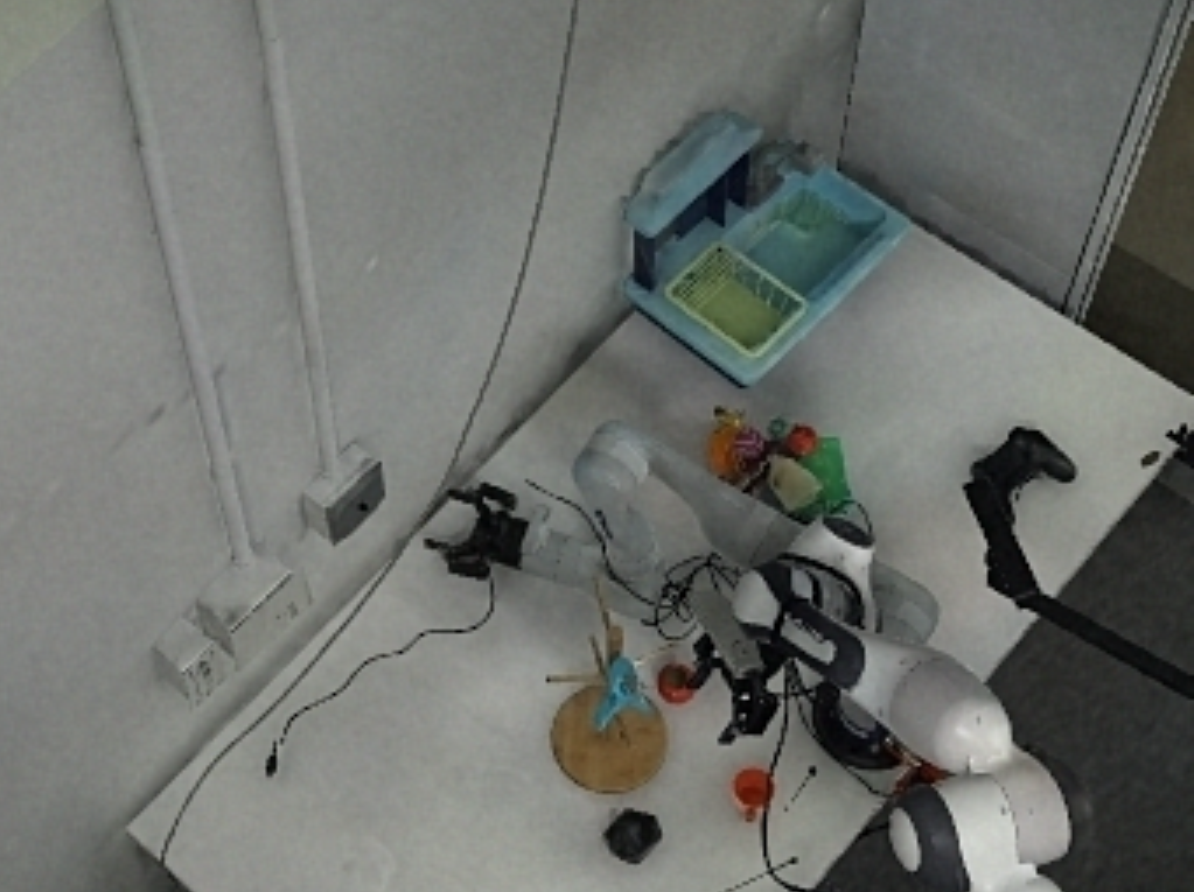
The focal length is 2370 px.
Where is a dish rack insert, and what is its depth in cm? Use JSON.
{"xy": [719, 302], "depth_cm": 367.9}
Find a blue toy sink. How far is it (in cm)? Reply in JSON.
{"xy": [768, 208], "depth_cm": 375.3}
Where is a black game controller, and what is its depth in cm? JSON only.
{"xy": [1034, 446], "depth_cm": 349.4}
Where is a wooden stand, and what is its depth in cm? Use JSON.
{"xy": [604, 760], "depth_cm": 332.1}
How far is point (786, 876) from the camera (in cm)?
322.1
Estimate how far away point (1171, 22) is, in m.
3.287
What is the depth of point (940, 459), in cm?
355.1
